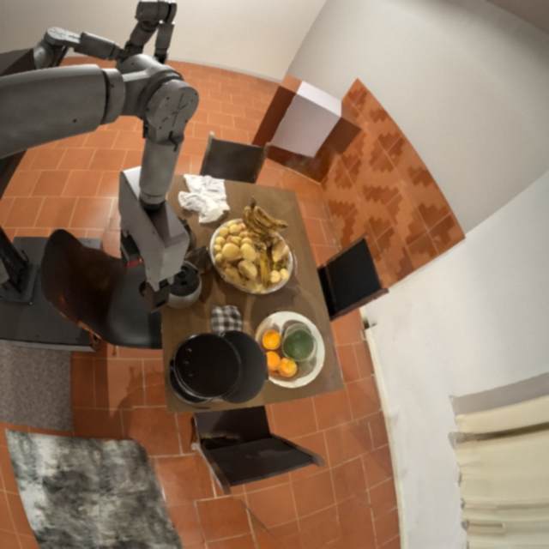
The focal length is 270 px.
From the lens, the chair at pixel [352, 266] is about 50.5 in away.
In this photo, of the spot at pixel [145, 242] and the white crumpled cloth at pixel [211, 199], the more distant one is the white crumpled cloth at pixel [211, 199].
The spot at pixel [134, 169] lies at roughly 15.1 in from the camera.
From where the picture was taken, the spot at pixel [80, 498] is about 31.3 in away.
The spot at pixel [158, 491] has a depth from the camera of 39.8 in.
